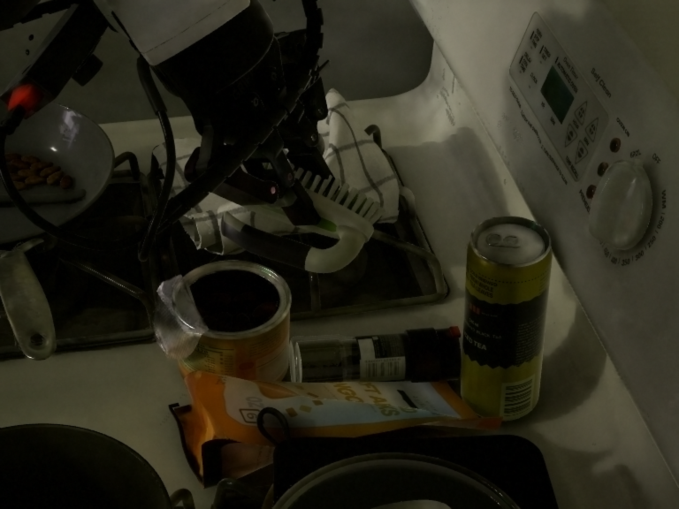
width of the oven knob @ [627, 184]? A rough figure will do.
0.04 m
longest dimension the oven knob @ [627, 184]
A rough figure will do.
0.05 m
